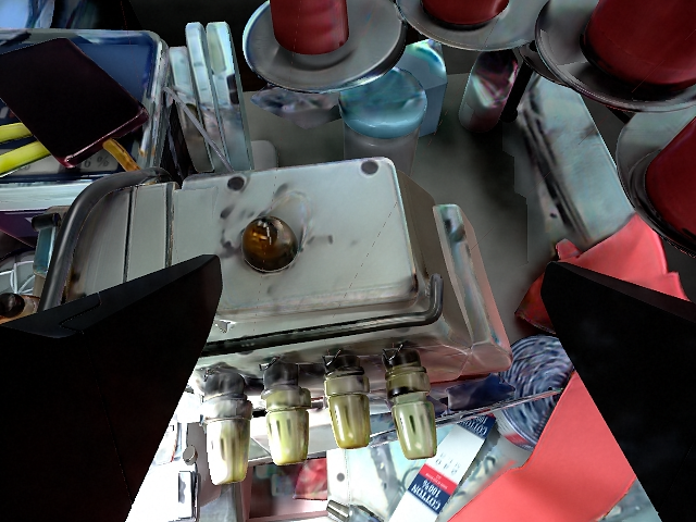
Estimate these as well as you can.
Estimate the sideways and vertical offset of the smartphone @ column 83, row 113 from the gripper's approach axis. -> The gripper should go 22.0 cm to the left and 1.9 cm up.
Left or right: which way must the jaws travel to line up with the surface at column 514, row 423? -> Right, no doubt.
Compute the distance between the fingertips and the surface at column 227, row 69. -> Roughly 29.4 cm.
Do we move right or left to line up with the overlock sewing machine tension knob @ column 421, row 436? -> From what I can see, right.
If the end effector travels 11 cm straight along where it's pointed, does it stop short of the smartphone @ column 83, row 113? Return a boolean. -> true
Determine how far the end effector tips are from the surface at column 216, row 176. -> roughly 14.4 cm
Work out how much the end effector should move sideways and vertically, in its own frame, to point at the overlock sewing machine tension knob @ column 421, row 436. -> To center the overlock sewing machine tension knob @ column 421, row 436 on the tool axis, the gripper moves 2.3 cm to the right and 9.5 cm down.
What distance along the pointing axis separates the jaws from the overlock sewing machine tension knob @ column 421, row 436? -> Looks like 3.4 cm.
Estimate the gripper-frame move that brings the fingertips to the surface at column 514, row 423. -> The fingertips will meet the surface at column 514, row 423 after a gripper-frame move of 12.2 cm to the right, 20.3 cm down and 14.6 cm forward.
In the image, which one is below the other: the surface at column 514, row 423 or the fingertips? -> The surface at column 514, row 423 appears below the fingertips in the image.
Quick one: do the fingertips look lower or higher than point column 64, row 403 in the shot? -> The fingertips are higher in the shot.
